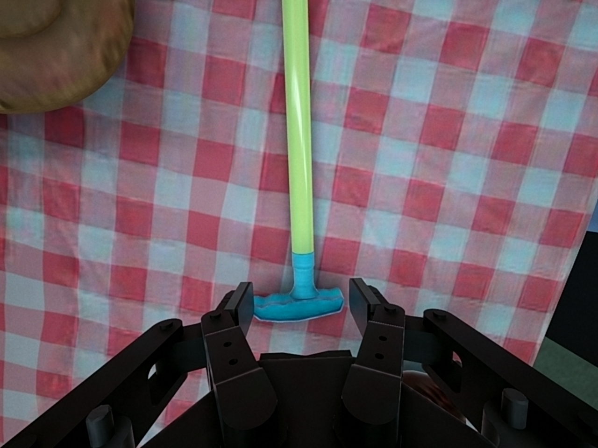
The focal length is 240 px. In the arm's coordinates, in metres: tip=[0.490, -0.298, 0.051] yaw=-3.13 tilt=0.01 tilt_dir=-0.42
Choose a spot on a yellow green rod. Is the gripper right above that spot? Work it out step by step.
Yellow green rod: at (296, 28)
Going straight down, the gripper lands at: (300, 272)
Offset right in the picture ≈ 0.002 m
Offset up in the picture ≈ 0.172 m
Picture right, in the arm's axes = (cos(yaw), sin(yaw)) = (cos(-3.13), sin(-3.13)) = (-1.000, -0.012)
Picture up, in the arm's axes = (-sin(yaw), cos(yaw)) = (0.012, -1.000)
Move = offset right × picture right + offset up × picture up = 0.002 × (-1.000, -0.012) + 0.172 × (0.012, -1.000) = (0.000, -0.172) m
Goal = tip + move = (0.490, -0.298) + (0.000, -0.172) = (0.490, -0.470) m
Length of the move = √(0.000² + (-0.172)²) = 0.172 m
Lined up (within 0.02 m)? 0.172 ≥ 0.02, so no
